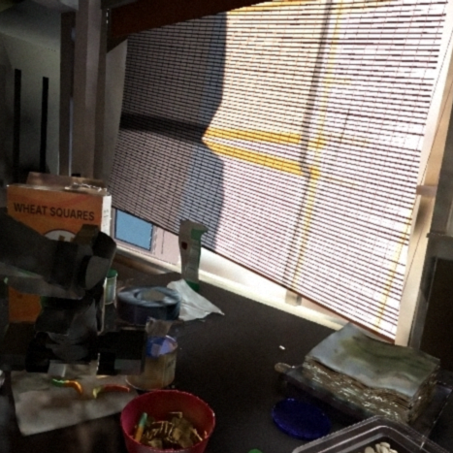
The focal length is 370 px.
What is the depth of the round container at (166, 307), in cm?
86.1
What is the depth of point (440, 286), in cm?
126.0
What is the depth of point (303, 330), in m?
0.937
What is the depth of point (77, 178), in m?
0.754
